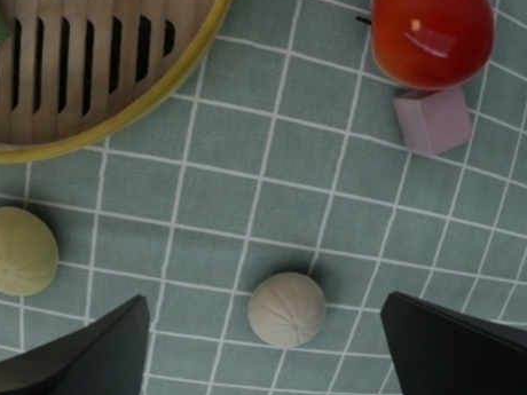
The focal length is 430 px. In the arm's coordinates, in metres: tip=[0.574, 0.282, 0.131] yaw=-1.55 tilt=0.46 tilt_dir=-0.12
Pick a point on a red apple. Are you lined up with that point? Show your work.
Red apple: at (432, 0)
Spot straight below the gripper: (226, 192)
Gap right in the image ≈ 0.090 m
Gap up in the image ≈ 0.110 m
Image right, in the arm's axes = (cos(yaw), sin(yaw)) = (cos(-1.55), sin(-1.55)) = (0.021, -1.000)
Image up, in the arm's axes = (-sin(yaw), cos(yaw)) = (1.000, 0.021)
Move = gap right * image right + gap up * image up = 0.090 * (0.021, -1.000) + 0.110 * (1.000, 0.021) = (0.112, -0.088) m
New position = tip + move = (0.574, 0.282) + (0.112, -0.088) = (0.686, 0.194) m
Distance to move = sqrt(0.112^2 + (-0.088)^2) = 0.142 m
Lined up (within 0.02 m)? 0.142 >= 0.02, so no
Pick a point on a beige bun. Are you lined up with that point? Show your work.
Beige bun: at (281, 300)
Spot straight below the gripper: (226, 192)
Gap right in the image ≈ 0.030 m
Gap up in the image ≈ -0.059 m
Image right, in the arm's axes = (cos(yaw), sin(yaw)) = (cos(-1.55), sin(-1.55)) = (0.021, -1.000)
Image up, in the arm's axes = (-sin(yaw), cos(yaw)) = (1.000, 0.021)
Move = gap right * image right + gap up * image up = 0.030 * (0.021, -1.000) + (-0.059) * (1.000, 0.021) = (-0.058, -0.031) m
New position = tip + move = (0.574, 0.282) + (-0.058, -0.031) = (0.516, 0.251) m
Distance to move = sqrt((-0.058)^2 + (-0.031)^2) = 0.066 m
Lined up (within 0.02 m)? 0.066 >= 0.02, so no
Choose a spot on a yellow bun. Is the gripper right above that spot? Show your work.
Yellow bun: at (24, 263)
Spot straight below the gripper: (226, 192)
Gap right in the image ≈ -0.119 m
Gap up in the image ≈ -0.030 m
Image right, in the arm's axes = (cos(yaw), sin(yaw)) = (cos(-1.55), sin(-1.55)) = (0.021, -1.000)
Image up, in the arm's axes = (-sin(yaw), cos(yaw)) = (1.000, 0.021)
Move = gap right * image right + gap up * image up = -0.119 * (0.021, -1.000) + (-0.030) * (1.000, 0.021) = (-0.032, 0.118) m
New position = tip + move = (0.574, 0.282) + (-0.032, 0.118) = (0.542, 0.400) m
Distance to move = sqrt((-0.032)^2 + 0.118^2) = 0.122 m
Lined up (within 0.02 m)? 0.122 >= 0.02, so no
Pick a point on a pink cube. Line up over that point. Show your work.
Pink cube: at (447, 113)
Spot straight below the gripper: (226, 192)
Gap right in the image ≈ 0.126 m
Gap up in the image ≈ 0.054 m
Image right, in the arm's axes = (cos(yaw), sin(yaw)) = (cos(-1.55), sin(-1.55)) = (0.021, -1.000)
Image up, in the arm's axes = (-sin(yaw), cos(yaw)) = (1.000, 0.021)
Move = gap right * image right + gap up * image up = 0.126 * (0.021, -1.000) + 0.054 * (1.000, 0.021) = (0.057, -0.125) m
New position = tip + move = (0.574, 0.282) + (0.057, -0.125) = (0.631, 0.157) m
Distance to move = sqrt(0.057^2 + (-0.125)^2) = 0.137 m
Lined up already (within 0.02 m)? 0.137 >= 0.02, so no
